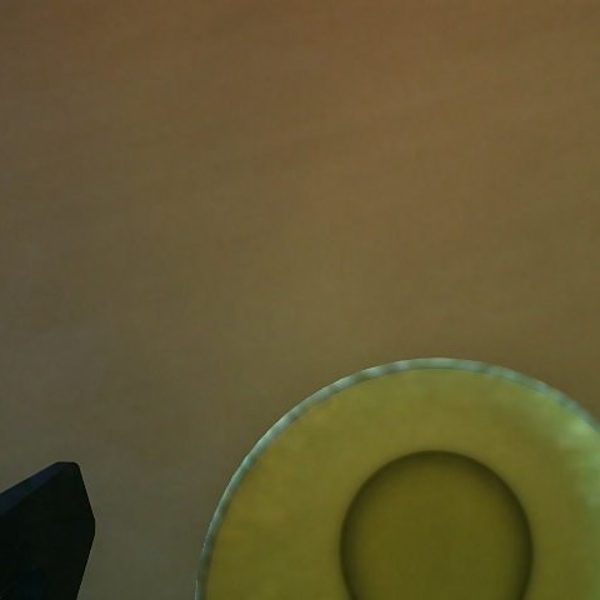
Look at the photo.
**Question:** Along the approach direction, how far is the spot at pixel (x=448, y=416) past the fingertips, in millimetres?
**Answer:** Looking down the gripper's axis, the fingertips are behind the spot at pixel (x=448, y=416) by 43 millimetres.

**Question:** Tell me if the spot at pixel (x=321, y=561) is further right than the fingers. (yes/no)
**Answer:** no

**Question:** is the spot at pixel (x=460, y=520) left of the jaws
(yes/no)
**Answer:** no

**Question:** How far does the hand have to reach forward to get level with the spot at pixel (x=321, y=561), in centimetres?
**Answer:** The fingertips would draw even with the spot at pixel (x=321, y=561) after a forward move of 4.2 centimetres.

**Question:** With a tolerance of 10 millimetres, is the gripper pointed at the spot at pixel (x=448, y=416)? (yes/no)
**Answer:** no

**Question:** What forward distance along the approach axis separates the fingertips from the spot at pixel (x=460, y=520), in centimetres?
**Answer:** To be level with the spot at pixel (x=460, y=520), the gripper must still advance 6.0 centimetres.

